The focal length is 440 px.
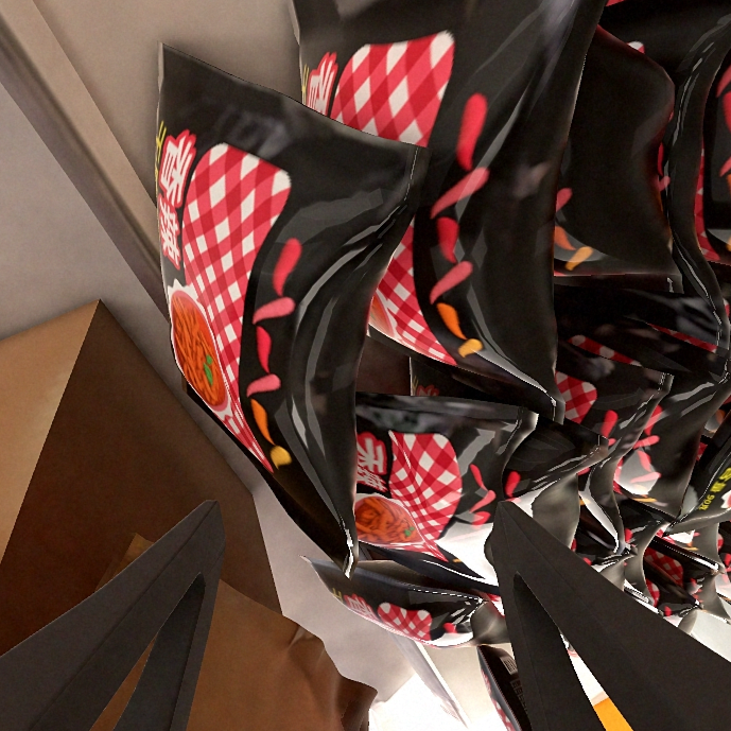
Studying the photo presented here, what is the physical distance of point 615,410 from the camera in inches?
8.62

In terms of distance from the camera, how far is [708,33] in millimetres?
135

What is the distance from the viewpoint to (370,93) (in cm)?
13.6

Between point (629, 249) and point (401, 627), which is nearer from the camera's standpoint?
point (629, 249)

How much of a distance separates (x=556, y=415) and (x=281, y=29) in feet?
0.62

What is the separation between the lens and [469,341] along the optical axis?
0.535 feet

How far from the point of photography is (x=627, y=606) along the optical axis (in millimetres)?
64

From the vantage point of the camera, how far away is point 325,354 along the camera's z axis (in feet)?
0.47

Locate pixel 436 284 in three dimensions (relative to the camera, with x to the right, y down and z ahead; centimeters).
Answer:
(2.4, -2.7, 14.7)

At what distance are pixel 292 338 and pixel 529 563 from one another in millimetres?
89

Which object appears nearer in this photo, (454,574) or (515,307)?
(515,307)

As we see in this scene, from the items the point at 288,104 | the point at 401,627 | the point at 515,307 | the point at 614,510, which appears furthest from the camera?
the point at 401,627

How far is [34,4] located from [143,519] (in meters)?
0.22

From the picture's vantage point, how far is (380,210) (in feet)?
0.38

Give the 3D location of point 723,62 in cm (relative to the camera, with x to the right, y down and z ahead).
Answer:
(11.2, -9.5, 14.0)

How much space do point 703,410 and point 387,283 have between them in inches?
6.83

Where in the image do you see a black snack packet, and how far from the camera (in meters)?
(244, 181), 0.138 meters

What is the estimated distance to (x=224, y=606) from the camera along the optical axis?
0.525 ft
